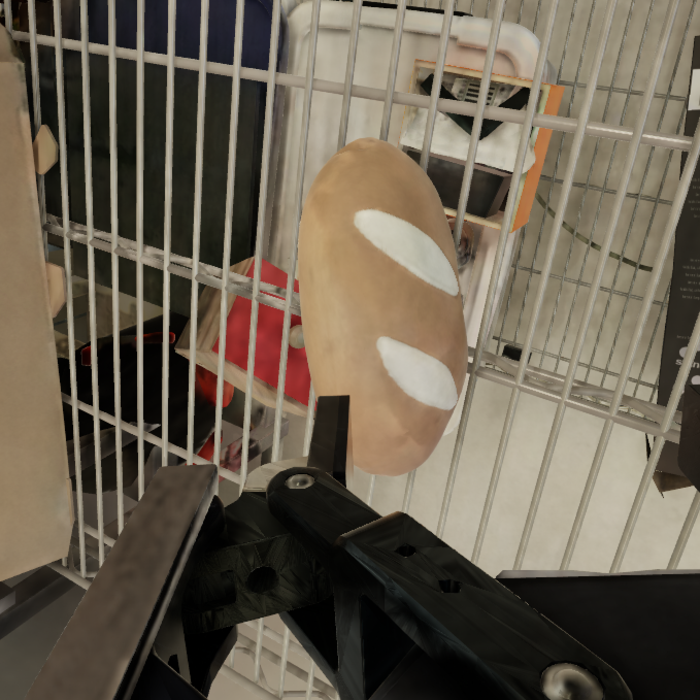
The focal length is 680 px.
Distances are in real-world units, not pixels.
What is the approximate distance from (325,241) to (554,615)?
18.3 cm

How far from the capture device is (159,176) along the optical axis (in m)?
0.85

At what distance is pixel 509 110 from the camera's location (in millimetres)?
268

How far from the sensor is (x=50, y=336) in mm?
434

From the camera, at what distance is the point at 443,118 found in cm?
65.2

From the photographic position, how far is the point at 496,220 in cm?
65.5

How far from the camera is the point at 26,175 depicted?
0.39 m

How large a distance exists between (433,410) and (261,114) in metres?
0.59

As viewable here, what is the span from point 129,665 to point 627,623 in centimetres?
5.9

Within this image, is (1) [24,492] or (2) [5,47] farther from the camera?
(1) [24,492]

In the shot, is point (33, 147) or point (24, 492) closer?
point (33, 147)

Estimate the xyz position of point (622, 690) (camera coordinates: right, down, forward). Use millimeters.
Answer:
(27, 33, 68)

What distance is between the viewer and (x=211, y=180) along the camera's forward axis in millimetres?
817

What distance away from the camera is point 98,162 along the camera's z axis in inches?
35.27

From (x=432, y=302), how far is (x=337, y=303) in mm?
36

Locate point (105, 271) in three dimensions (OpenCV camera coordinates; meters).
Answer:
(-0.344, -0.110, 0.954)

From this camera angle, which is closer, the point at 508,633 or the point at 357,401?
the point at 508,633
